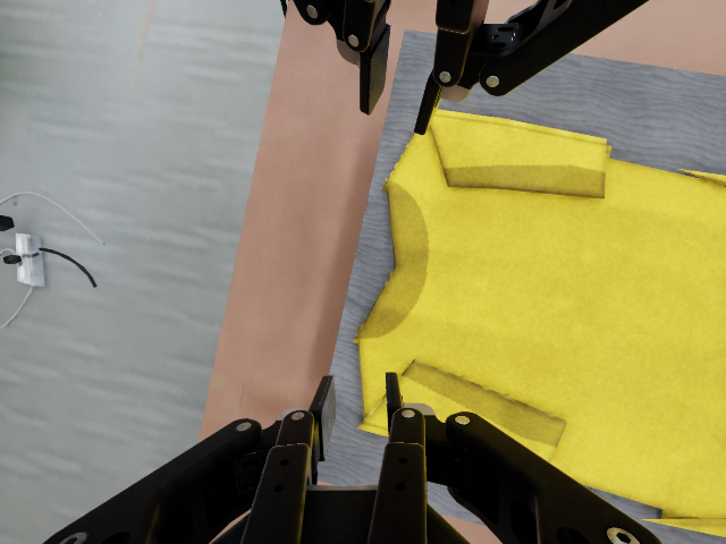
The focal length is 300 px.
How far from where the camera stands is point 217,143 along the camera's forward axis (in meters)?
1.136

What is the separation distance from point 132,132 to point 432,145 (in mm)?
1399

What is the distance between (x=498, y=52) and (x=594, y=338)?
0.201 meters

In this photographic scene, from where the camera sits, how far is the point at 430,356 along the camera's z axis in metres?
0.221

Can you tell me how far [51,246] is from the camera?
115.5 cm

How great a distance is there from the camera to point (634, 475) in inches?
8.15

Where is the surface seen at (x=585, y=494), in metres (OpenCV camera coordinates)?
(0.054, 0.054, 0.072)

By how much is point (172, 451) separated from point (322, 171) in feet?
4.030

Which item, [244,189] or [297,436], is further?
[244,189]

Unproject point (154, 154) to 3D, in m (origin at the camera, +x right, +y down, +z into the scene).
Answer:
(-0.795, -0.448, 1.150)

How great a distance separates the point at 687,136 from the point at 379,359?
0.927ft

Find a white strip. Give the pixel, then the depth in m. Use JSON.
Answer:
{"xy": [32, 266], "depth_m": 1.113}

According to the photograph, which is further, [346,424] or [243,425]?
[346,424]

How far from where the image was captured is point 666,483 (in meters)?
0.205

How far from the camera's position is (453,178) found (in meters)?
0.224

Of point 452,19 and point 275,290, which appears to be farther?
point 275,290

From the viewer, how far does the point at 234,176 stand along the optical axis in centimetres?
112.3

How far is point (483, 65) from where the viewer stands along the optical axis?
0.116m
